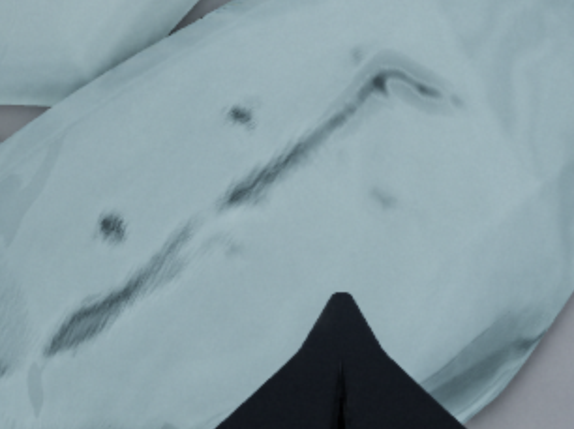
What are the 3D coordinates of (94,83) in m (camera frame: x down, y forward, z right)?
(-0.083, 0.273, -0.126)

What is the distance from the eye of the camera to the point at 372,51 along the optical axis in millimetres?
247

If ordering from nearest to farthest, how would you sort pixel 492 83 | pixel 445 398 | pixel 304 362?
pixel 304 362, pixel 445 398, pixel 492 83

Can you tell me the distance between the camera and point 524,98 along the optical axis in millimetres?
240

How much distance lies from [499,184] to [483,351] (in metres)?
0.092

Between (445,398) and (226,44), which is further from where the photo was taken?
(226,44)

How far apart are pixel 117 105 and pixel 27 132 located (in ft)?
0.234

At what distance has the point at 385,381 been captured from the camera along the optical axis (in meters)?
0.066

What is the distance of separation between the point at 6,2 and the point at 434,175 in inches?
14.13

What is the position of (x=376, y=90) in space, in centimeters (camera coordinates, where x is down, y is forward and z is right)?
(-6.7, 23.7, 4.7)

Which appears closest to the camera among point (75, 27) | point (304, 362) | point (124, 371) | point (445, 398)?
point (304, 362)

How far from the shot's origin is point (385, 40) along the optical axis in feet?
0.820

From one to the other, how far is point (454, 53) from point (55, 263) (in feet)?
0.805

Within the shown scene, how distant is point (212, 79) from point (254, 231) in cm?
9.3

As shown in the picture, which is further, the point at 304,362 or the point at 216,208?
the point at 216,208

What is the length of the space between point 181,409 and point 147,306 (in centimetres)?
4.9

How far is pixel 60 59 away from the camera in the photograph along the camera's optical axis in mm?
294

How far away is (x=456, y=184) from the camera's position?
221 mm

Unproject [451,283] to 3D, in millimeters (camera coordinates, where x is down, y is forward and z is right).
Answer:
(34, 210, 78)

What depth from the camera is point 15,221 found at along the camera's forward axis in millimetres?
218

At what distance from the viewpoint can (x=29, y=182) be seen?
0.740ft

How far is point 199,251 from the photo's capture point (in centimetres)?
21.1

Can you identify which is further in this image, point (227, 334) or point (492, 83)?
point (492, 83)
